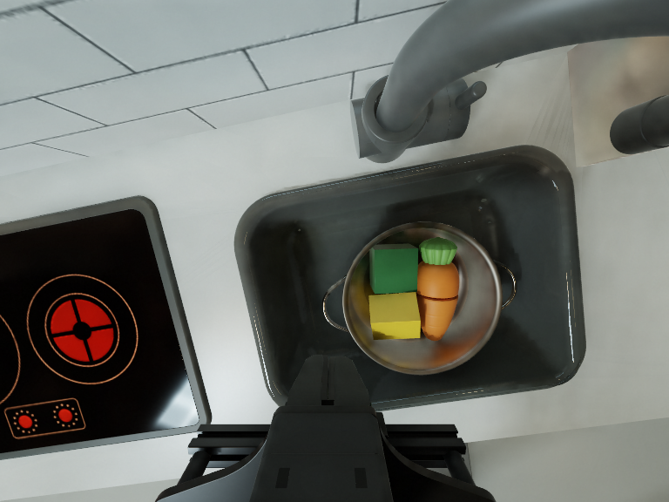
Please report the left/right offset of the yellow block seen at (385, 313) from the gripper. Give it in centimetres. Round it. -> right by 5
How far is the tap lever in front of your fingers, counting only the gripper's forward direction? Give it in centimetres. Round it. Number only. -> 2
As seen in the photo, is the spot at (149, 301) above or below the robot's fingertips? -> above
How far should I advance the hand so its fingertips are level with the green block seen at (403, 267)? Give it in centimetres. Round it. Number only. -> 9
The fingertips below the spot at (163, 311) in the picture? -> yes
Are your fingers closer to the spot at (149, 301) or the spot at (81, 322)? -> spot at (149, 301)
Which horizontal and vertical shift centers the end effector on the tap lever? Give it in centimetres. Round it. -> right by 7 / up by 14
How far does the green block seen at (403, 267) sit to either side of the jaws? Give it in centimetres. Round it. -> right by 6
